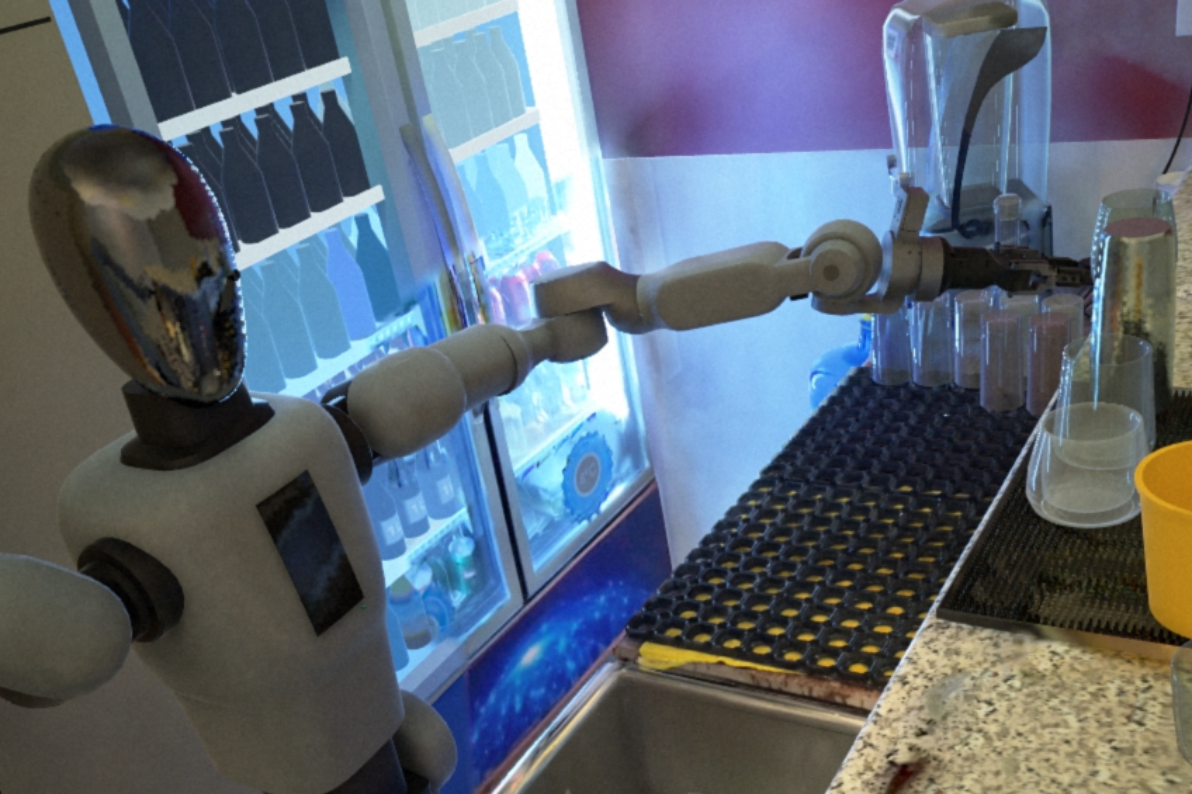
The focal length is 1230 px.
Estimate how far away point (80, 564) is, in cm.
109.8
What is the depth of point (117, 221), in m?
0.99
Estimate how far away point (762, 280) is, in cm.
142.5
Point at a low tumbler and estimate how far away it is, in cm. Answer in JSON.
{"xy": [1060, 467], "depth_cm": 104.6}
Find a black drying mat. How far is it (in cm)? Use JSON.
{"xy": [873, 616], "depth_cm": 146.0}
